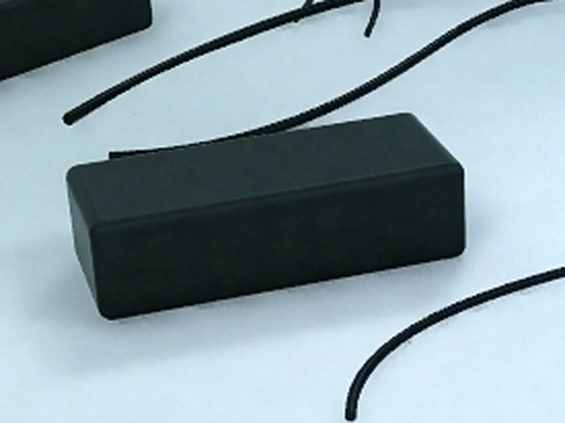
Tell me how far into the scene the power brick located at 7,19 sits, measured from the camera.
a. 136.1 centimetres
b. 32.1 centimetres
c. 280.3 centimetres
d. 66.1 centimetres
d

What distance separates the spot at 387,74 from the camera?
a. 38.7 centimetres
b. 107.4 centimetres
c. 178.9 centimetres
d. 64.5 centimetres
d

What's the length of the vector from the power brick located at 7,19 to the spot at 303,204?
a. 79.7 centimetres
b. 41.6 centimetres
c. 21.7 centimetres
c

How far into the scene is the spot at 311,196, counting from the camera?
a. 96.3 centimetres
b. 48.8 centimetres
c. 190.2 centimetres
b

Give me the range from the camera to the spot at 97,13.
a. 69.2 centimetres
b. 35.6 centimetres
a

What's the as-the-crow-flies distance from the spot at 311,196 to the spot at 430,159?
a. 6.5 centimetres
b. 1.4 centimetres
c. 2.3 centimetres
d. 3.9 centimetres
d

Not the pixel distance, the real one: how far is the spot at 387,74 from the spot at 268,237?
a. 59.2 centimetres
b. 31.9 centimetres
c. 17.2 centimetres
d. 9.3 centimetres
c

